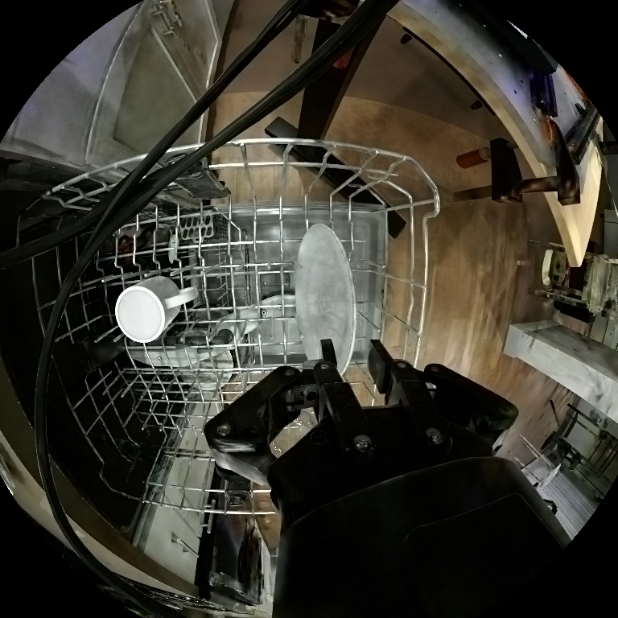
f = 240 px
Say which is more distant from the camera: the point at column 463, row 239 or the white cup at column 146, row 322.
I'd go with the point at column 463, row 239.
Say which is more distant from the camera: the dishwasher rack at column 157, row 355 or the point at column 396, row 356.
I'd go with the point at column 396, row 356.
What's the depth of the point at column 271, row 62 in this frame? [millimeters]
It's about 684 mm away.
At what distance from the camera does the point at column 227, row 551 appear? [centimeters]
About 50.1 cm from the camera.
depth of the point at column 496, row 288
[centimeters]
Roughly 112.4 cm from the viewpoint.
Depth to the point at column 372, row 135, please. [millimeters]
It's about 844 mm away.
